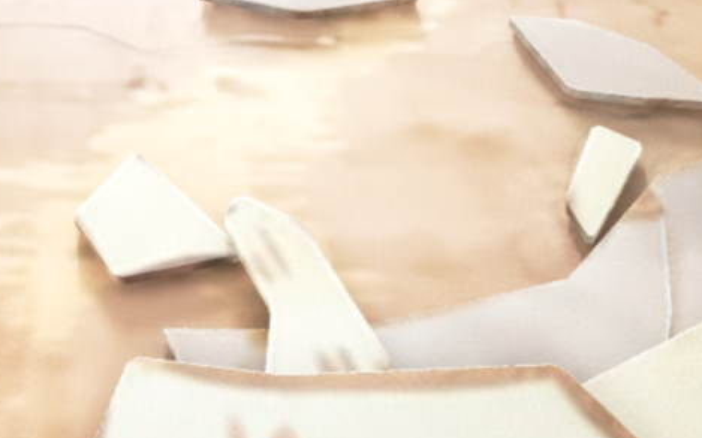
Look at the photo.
The camera is separated from the surface at <585, 79> by 8.8 inches.
From where the picture was taken, the surface at <669, 265> is about 7.9 inches away.
The surface at <669, 265> lies at a distance from the surface at <351, 192> of about 2.1 inches.
The surface at <351, 192> sits 8.3 inches from the camera.
Of the surface at <624, 402> and the surface at <370, 195>, the lower depth value goes to the surface at <624, 402>.
The Euclidean distance from the surface at <65, 75> to the surface at <602, 65> measures 3.8 inches.
The estimated depth of the surface at <602, 65> from the camera is 8.9 inches.
The surface at <65, 75> sits 8.9 inches from the camera.
